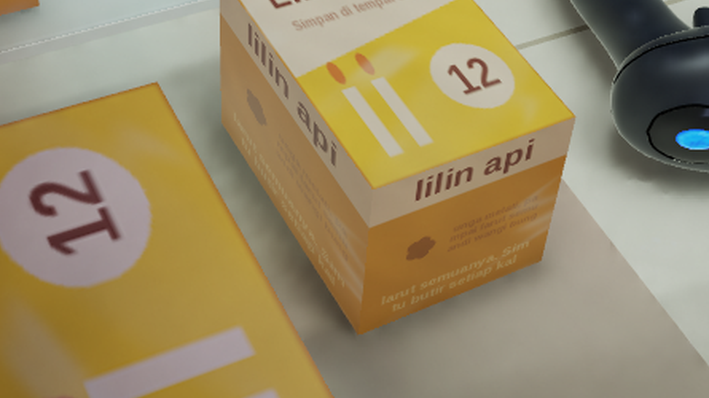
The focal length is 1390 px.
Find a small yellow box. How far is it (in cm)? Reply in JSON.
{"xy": [378, 174], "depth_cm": 31.7}
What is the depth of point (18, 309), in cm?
23.3
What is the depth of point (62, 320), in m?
0.232
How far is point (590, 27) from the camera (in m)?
0.603
